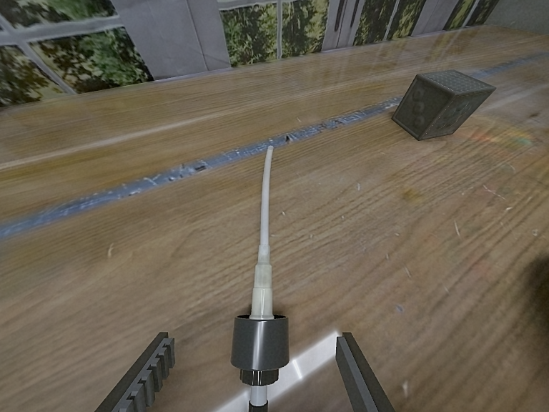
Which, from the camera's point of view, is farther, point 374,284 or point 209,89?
point 209,89

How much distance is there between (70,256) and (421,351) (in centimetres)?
25.3

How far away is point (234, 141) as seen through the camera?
0.213 m

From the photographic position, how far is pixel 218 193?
0.543ft

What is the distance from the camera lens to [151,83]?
31.1 cm

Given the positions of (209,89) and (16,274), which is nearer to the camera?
(16,274)

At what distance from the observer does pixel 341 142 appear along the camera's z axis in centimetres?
21.1

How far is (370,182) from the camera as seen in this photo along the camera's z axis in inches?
6.82

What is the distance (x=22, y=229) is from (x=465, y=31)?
106.8 centimetres

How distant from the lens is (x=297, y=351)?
0.099m

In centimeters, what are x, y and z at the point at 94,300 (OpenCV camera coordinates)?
(-12.3, 6.4, 11.4)

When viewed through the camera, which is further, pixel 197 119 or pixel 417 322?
pixel 197 119

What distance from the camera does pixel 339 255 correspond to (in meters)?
0.131

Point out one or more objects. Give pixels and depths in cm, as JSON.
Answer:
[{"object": "dark grey block", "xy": [442, 100], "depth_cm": 18.0}]

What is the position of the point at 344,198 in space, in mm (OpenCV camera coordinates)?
(68, -7, 162)

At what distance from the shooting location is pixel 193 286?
0.389 ft

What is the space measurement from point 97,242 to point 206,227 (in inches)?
3.45
